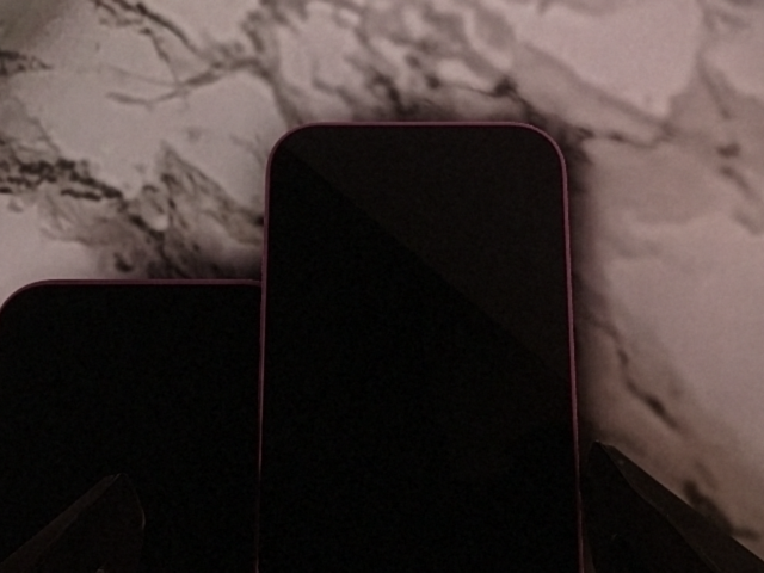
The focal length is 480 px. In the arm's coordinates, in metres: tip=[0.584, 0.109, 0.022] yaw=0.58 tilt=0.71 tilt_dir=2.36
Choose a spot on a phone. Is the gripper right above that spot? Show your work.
Phone: pixel (388, 250)
Spot straight below the gripper: (370, 470)
Offset right in the image ~ 0.006 m
Offset up in the image ~ 0.049 m
Image right, in the arm's axes = (cos(yaw), sin(yaw)) = (cos(0.58), sin(0.58)) = (0.836, 0.548)
Image up, in the arm's axes = (-sin(yaw), cos(yaw)) = (-0.548, 0.836)
Move = offset right * image right + offset up * image up = 0.006 * (0.836, 0.548) + 0.049 * (-0.548, 0.836) = (-0.022, 0.044) m
Target = tip + move = (0.584, 0.109) + (-0.022, 0.044) = (0.562, 0.153) m
Length of the move = sqrt((-0.022)**2 + 0.044**2) = 0.049 m
Lined up (within 0.02 m)? 0.049 >= 0.02, so no
